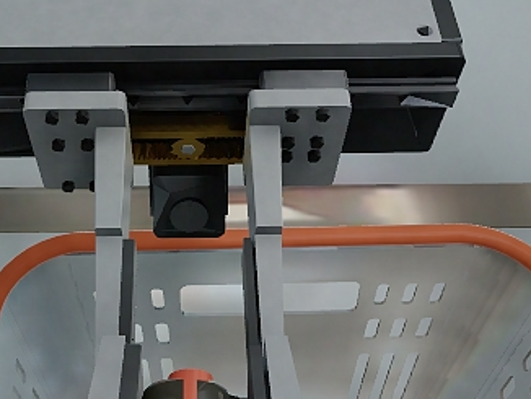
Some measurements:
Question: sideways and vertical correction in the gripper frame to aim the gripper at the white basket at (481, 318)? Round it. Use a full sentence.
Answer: To line the gripper up with the white basket at (481, 318) in its own frame, it should move 7in to the right and 9in down.

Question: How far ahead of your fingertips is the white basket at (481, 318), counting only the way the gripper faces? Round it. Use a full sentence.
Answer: Projected onto the approach axis, the distance from the fingertips to the white basket at (481, 318) comes to 11in.

